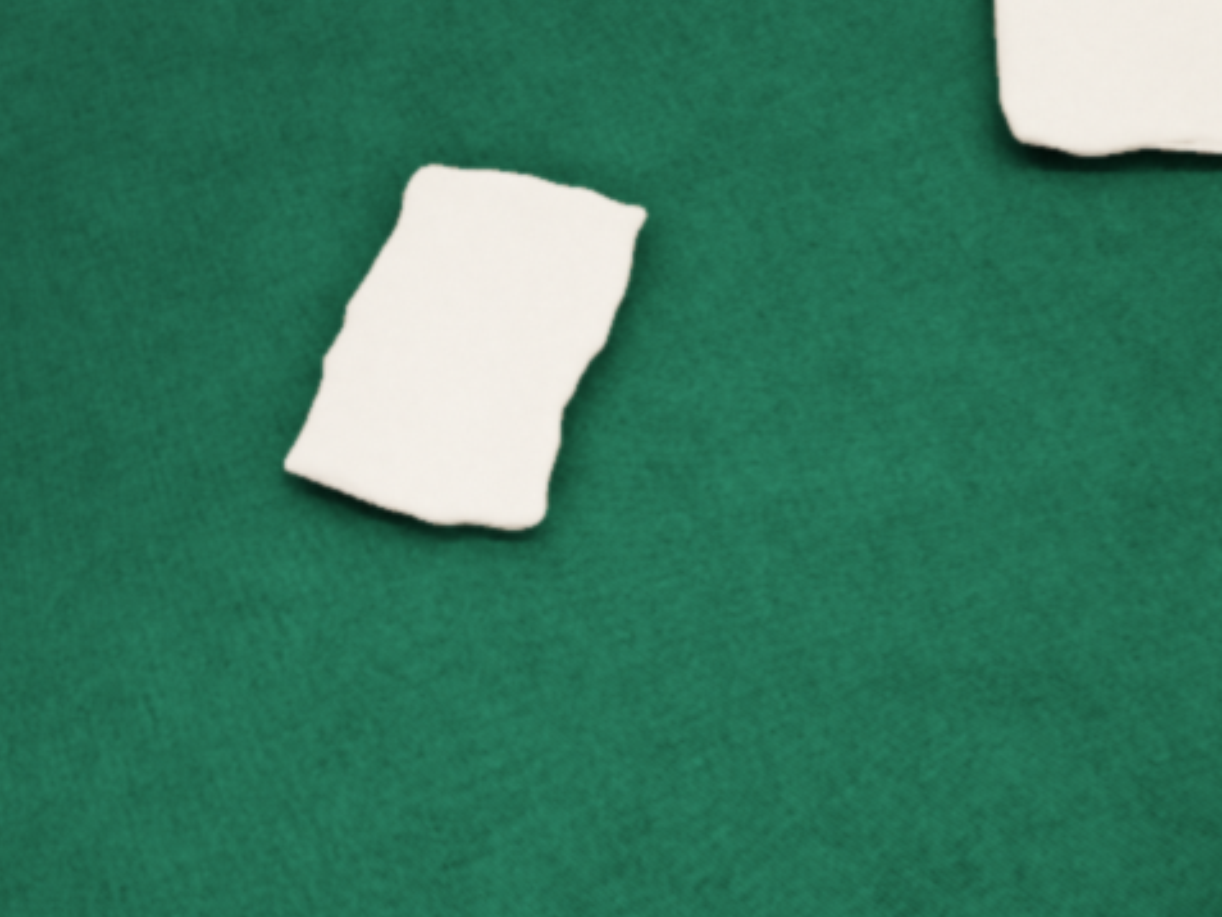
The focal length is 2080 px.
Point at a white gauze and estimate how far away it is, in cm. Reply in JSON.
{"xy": [449, 318], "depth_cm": 38.4}
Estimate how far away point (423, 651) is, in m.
0.36
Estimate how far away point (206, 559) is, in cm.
37.5
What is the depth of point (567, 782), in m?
0.34
